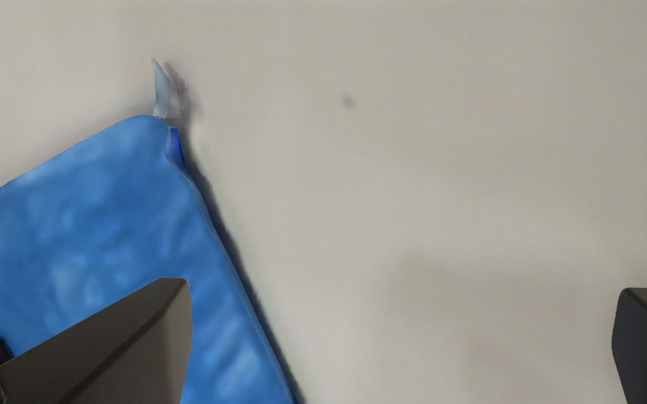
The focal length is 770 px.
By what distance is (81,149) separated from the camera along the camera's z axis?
0.197m

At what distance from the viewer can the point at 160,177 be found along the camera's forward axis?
0.614 feet

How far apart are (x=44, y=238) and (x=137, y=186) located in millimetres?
34

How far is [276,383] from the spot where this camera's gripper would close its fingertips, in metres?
0.077

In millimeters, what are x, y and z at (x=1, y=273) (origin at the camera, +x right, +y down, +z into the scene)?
(-89, 20, 213)

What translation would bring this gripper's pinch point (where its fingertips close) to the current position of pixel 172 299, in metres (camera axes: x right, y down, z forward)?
(-0.031, -0.004, -0.012)

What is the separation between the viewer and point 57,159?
20.1cm

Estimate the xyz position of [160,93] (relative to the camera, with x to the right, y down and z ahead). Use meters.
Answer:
(-0.039, -0.026, 0.185)

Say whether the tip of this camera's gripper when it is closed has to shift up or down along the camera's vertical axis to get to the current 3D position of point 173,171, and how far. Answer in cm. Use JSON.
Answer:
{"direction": "up", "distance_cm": 2.4}

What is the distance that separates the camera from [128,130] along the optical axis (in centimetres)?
19.0

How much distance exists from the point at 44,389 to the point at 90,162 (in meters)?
0.131

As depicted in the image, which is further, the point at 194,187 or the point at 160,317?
the point at 194,187

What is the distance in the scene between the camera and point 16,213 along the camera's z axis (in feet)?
0.681

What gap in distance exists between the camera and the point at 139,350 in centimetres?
8.7

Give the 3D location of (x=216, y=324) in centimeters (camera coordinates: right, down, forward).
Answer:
(-2.5, 2.9, 18.2)

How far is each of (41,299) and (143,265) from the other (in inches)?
1.41

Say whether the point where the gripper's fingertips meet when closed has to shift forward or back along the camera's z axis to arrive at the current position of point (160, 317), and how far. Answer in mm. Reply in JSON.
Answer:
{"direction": "back", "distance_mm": 18}

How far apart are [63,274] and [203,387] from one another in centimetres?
5.0

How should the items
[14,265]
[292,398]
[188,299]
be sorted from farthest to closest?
[14,265] → [292,398] → [188,299]

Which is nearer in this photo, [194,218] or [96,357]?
[96,357]

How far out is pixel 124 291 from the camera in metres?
0.191

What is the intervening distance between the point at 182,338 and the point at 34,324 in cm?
12.0

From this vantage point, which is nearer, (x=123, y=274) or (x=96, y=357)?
(x=96, y=357)

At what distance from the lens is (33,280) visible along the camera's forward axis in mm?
205

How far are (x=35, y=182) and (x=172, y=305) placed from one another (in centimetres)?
12.2

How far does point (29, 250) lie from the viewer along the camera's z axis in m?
0.205

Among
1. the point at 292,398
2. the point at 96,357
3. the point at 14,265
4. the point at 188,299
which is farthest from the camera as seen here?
the point at 14,265
